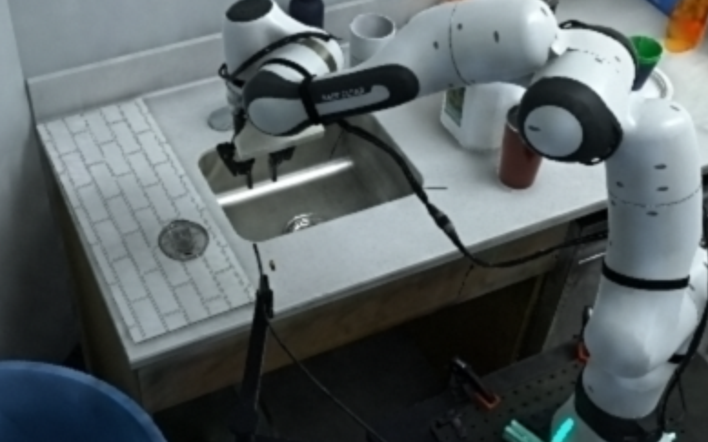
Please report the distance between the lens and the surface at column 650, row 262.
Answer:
1.23 meters
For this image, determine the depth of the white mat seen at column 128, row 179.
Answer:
1.77 meters
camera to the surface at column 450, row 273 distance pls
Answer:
1.80 meters
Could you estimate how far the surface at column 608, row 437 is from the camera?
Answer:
1.46 meters
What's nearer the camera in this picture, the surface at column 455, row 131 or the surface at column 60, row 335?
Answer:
the surface at column 455, row 131
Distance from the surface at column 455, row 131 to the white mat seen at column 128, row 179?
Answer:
0.64 meters
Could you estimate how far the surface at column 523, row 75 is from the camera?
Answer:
1.21 meters
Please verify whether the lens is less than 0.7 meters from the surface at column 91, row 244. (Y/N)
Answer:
N
